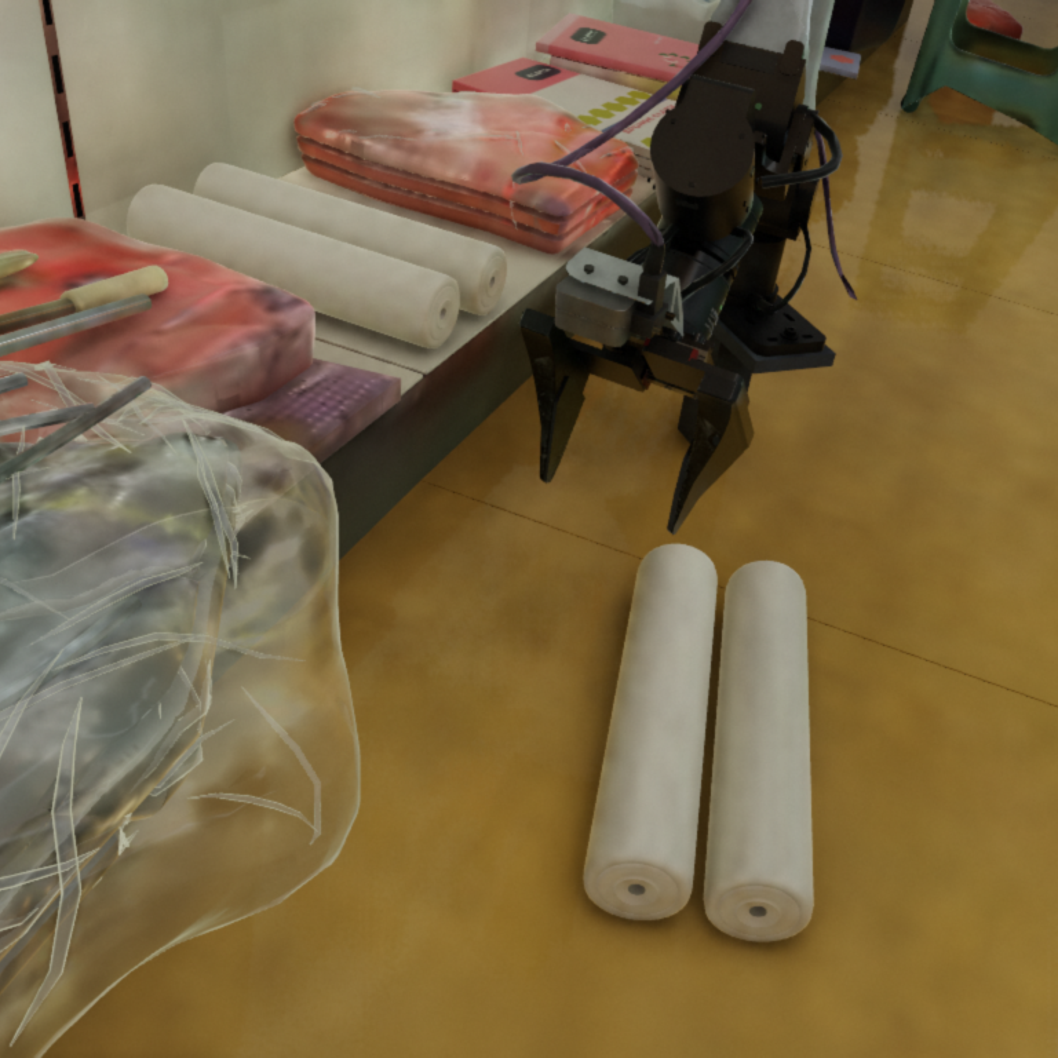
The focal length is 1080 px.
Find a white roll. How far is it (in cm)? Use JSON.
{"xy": [624, 834], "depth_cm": 60.0}
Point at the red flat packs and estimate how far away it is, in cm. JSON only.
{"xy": [522, 234], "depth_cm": 109.9}
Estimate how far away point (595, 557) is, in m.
0.89
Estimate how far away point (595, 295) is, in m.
0.57
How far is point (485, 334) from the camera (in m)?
0.96
